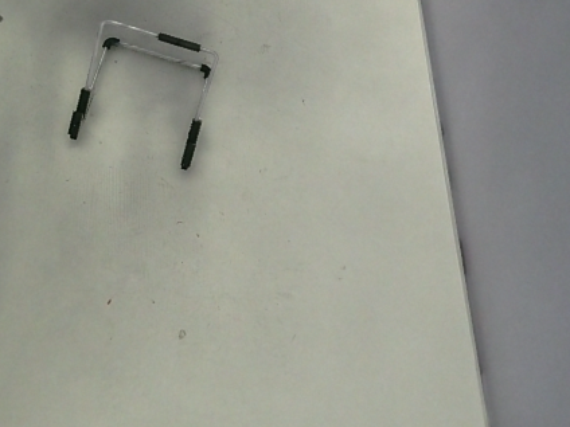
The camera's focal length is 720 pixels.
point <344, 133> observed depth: 1047 mm
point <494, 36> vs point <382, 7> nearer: Point <494, 36>
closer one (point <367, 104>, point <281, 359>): Point <281, 359>
